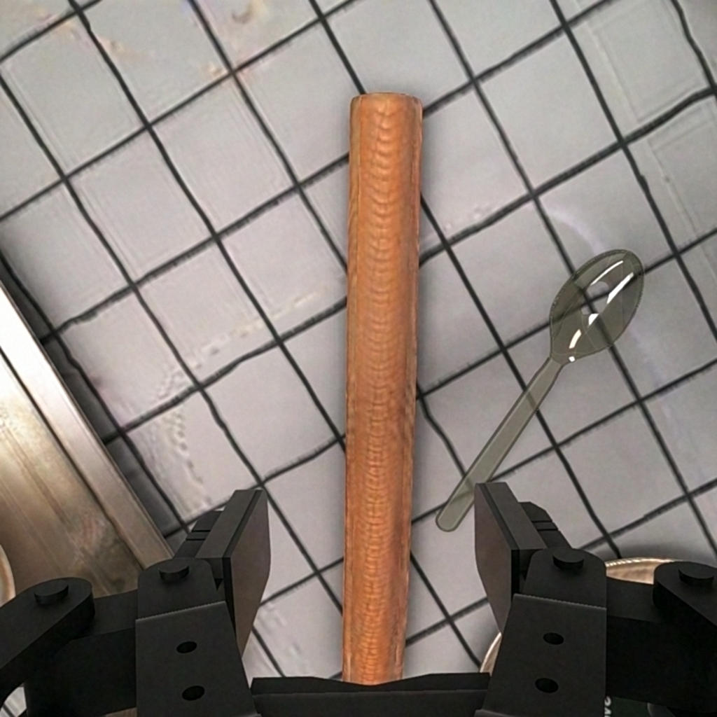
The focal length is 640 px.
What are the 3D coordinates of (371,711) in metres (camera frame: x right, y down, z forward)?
(0.002, 0.042, 0.076)

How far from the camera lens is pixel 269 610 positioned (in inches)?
10.93

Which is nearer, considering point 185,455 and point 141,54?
point 141,54

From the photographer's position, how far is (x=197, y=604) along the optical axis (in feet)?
0.323

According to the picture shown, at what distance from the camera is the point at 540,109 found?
0.787 ft

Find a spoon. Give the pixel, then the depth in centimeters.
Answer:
(622, 301), 25.0 centimeters

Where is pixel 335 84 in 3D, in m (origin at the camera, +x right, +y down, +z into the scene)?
(-0.008, -0.102, 0.237)

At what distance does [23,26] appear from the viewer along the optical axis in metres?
0.235

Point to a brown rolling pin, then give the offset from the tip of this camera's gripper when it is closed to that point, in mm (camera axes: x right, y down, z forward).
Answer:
(391,255), offset (8, -77, 76)

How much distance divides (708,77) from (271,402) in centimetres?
20.8

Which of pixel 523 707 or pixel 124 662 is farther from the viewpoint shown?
pixel 124 662

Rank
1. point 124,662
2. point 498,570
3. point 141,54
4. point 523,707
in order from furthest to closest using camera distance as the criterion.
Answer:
point 141,54, point 498,570, point 124,662, point 523,707

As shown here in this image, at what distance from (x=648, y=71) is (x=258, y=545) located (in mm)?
219

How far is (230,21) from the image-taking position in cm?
23.4

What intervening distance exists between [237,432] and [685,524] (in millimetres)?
193

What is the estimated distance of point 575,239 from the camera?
249 millimetres

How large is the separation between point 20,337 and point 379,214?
139mm

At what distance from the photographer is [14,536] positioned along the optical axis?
0.269 m

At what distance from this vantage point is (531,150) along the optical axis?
243 mm
